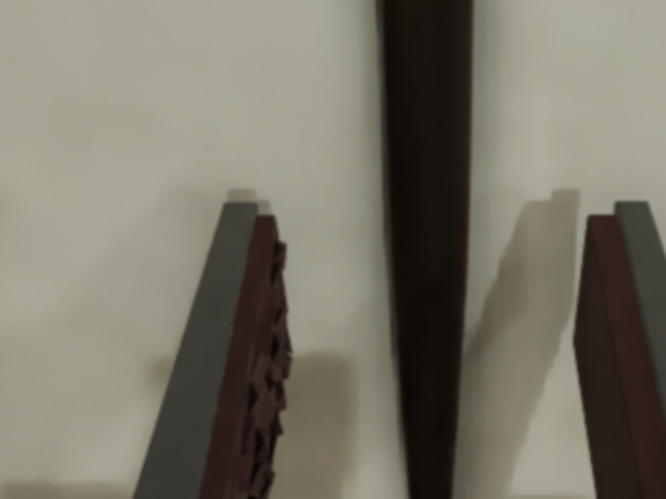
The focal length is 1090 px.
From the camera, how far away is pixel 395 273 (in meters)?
0.139

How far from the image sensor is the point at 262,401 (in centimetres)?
10.4

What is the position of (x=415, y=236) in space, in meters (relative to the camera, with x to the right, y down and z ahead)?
(0.010, -0.002, 0.134)

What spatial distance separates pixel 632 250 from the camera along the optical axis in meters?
0.106

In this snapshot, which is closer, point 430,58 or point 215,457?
point 215,457

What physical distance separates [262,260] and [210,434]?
0.88 inches

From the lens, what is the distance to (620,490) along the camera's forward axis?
0.308 ft

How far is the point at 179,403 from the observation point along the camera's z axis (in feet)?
0.309

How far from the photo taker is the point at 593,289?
0.355 feet

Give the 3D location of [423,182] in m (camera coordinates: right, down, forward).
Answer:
(0.011, -0.008, 0.129)

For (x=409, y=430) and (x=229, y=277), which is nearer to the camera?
(x=229, y=277)

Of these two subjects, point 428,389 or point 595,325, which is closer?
point 595,325

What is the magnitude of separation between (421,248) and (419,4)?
0.032 m

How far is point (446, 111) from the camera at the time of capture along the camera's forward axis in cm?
12.4

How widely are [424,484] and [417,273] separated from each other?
39 millimetres

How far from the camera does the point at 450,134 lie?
0.126 meters

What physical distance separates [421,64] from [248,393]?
0.044 metres
